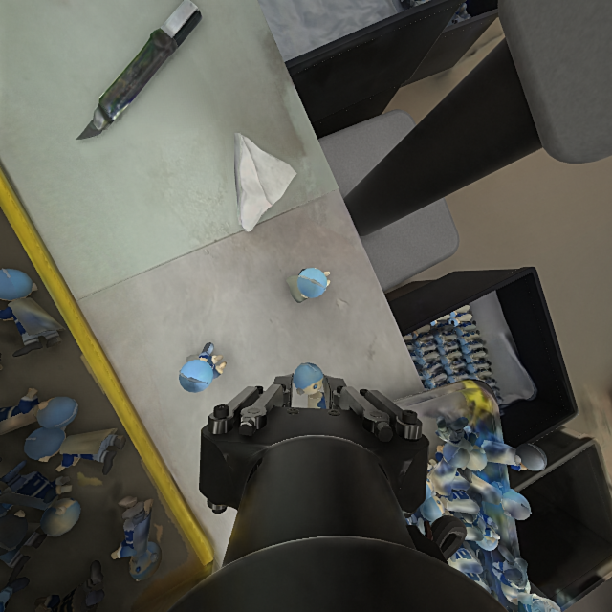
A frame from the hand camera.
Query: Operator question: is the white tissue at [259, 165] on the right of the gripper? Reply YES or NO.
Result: NO
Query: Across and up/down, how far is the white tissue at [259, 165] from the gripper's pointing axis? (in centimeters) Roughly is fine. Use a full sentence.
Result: The sideways and vertical offset from the gripper's axis to the white tissue at [259, 165] is 4 centimeters to the left and 19 centimeters up.
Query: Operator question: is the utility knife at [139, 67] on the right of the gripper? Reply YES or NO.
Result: NO
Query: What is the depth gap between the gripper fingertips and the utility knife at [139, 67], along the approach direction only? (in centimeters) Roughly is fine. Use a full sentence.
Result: Counting only the direction the gripper points, the utility knife at [139, 67] is ahead of the jaw tips by 2 centimeters.
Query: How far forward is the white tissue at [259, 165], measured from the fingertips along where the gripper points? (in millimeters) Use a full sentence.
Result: The fingertips would draw even with the white tissue at [259, 165] after a forward move of 44 millimeters.
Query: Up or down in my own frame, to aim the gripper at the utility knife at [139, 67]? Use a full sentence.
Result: To aim directly at the utility knife at [139, 67], the end effector must shift, in its own frame, up.
